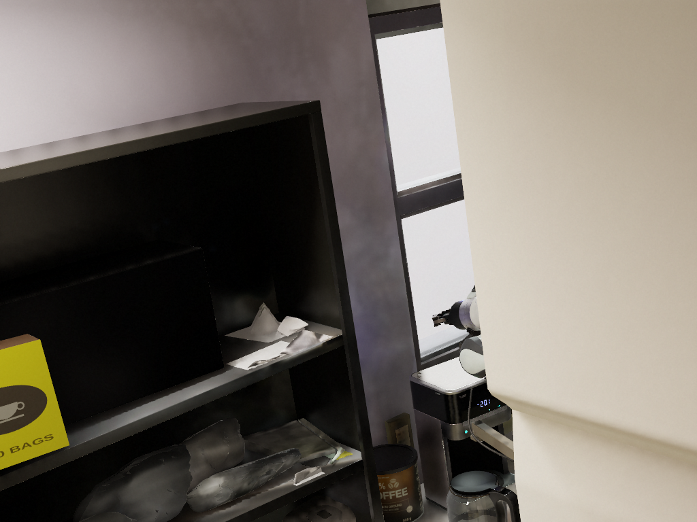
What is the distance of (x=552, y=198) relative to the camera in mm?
1091

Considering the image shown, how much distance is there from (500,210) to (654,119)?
245mm

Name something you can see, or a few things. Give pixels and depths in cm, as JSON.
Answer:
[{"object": "white sheet", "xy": [243, 362], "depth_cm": 222.9}, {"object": "pointed white pyramid", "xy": [265, 328], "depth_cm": 239.9}]

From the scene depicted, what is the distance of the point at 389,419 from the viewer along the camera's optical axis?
2.822 metres

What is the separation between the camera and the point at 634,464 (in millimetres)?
1147

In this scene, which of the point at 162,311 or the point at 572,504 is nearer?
the point at 572,504

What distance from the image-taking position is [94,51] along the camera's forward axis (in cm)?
219.4

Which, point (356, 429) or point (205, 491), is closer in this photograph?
point (205, 491)

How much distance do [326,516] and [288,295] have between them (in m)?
0.555

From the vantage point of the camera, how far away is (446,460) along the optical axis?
261.2cm

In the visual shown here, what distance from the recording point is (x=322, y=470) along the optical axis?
2.341m

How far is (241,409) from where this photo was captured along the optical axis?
8.259ft

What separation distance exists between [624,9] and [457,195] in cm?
206.6

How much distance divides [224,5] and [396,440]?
1.271m

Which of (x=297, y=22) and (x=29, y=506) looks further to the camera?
(x=297, y=22)

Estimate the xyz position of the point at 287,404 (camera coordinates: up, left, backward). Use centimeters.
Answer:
(-37.5, 15.8, -260.3)

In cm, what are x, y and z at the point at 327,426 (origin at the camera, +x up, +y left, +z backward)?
(-41.6, 5.2, -251.4)

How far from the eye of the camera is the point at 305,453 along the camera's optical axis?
2420mm
